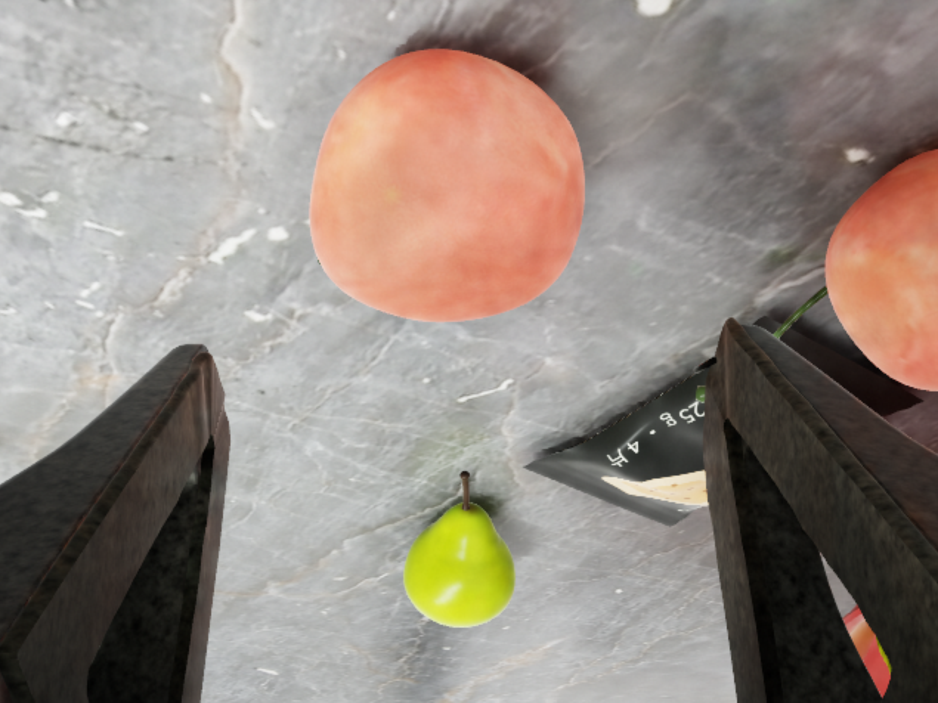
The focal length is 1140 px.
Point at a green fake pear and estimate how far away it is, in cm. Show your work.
Pixel: (436, 572)
Endpoints: (404, 583), (497, 534)
Size in the image = √((497 - 404)² + (583 - 534)²) = 105 px
Real size ≈ 2.9 cm
Distance from the camera = focal length · real size / size in the image = 1140 · 2.9 / 105 = 31.5 cm
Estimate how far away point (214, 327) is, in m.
0.25
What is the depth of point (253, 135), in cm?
20.5
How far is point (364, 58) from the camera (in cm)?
19.0
